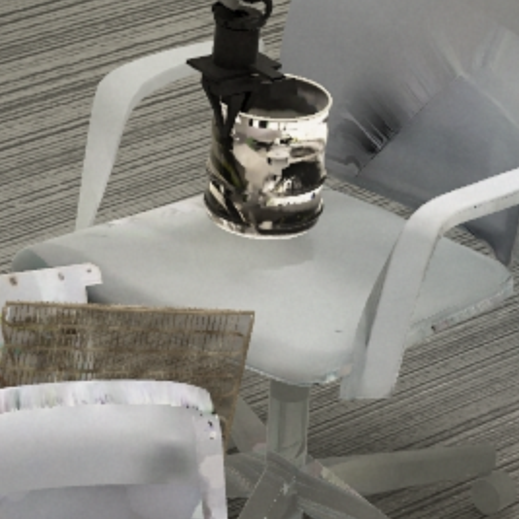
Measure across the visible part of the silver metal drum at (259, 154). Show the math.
Physical size ≈ 14.6 cm
Edge pixels: (210, 149), (324, 162)
Size in the image = sqrt((324 - 210)^2 + (162 - 149)^2) = 115 px
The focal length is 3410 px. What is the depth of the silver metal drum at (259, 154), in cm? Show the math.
Distance = focal length * physical size / size in the image = 3410 * 14.6 / 115 = 432.9 cm
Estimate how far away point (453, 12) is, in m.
4.464
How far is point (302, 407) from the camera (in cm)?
448.0
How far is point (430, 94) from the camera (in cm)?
449.2
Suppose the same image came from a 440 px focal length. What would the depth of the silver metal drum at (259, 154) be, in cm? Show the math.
Distance = focal length * physical size / size in the image = 440 * 14.6 / 115 = 55.9 cm
